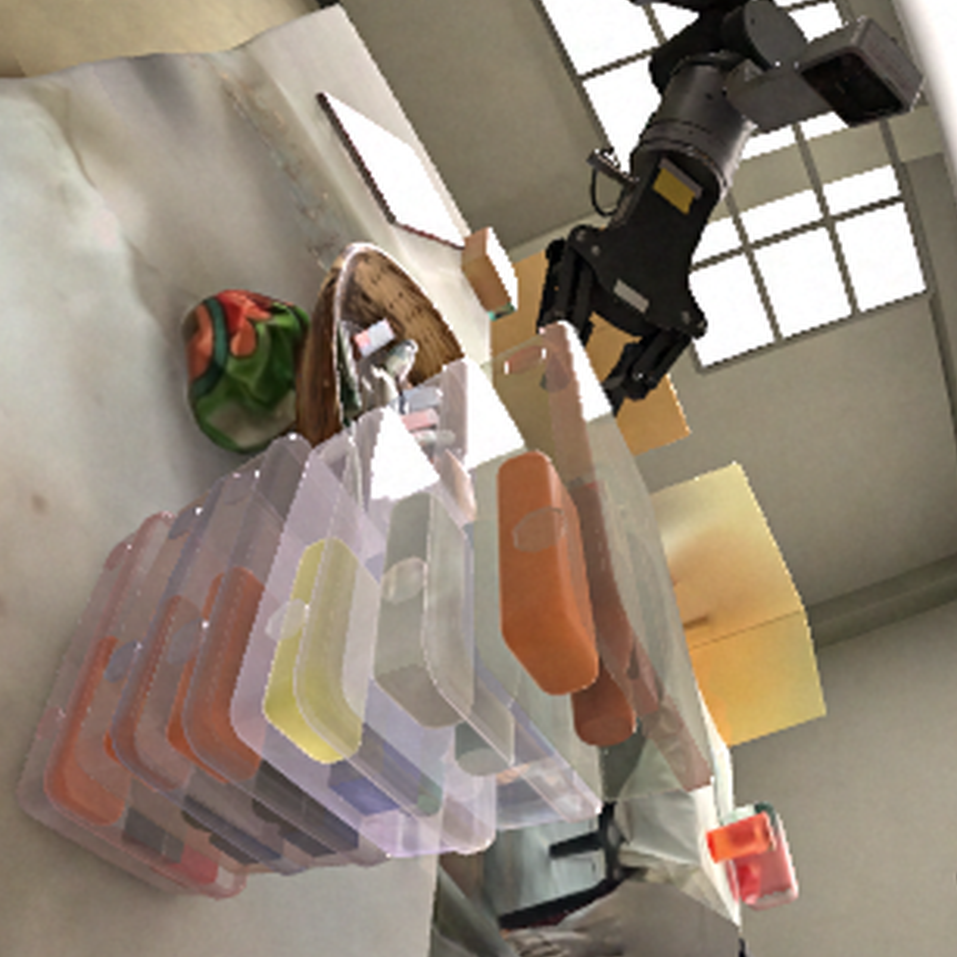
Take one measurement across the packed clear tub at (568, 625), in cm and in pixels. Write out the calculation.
True size ≈ 16.2 cm
Edges: (511, 349), (619, 800)
Apparent size = √((619 - 511)² + (800 - 349)²) = 464 px
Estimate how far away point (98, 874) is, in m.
0.27
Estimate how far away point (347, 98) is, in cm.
91.3
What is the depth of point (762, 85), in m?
0.31
